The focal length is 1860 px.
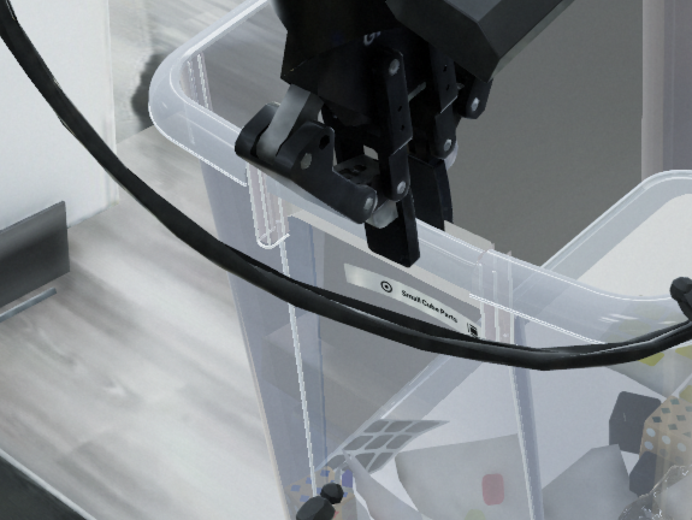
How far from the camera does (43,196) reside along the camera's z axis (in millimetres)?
2658

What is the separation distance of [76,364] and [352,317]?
6.855 feet

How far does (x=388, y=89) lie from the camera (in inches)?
25.40

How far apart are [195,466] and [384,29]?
5.981 ft

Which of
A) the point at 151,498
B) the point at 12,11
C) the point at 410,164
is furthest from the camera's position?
the point at 151,498

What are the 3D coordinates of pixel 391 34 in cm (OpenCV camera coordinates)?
(1.6, -7.8, 64.5)

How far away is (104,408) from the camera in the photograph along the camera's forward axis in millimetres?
2486

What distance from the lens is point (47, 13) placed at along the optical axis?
8.271ft

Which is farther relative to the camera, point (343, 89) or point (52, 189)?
point (52, 189)

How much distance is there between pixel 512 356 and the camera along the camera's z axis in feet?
1.766

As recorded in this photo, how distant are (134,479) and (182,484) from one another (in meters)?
0.062

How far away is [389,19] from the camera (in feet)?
2.007

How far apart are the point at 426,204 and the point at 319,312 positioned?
8.43 inches

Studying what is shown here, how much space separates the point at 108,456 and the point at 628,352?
6.241ft

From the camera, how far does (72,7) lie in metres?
2.552

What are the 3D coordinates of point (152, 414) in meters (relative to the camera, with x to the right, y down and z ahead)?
(-0.258, 0.206, 2.478)

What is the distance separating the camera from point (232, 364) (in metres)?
2.576

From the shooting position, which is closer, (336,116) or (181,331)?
(336,116)

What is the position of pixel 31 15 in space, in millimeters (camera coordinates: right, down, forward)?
(-423, -330, 2501)

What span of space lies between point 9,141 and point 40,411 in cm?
37.9

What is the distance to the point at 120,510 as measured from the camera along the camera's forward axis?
7.602 feet

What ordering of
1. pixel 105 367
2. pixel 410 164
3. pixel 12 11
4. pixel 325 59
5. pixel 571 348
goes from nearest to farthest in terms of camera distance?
1. pixel 12 11
2. pixel 571 348
3. pixel 325 59
4. pixel 410 164
5. pixel 105 367

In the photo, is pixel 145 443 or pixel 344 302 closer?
pixel 344 302
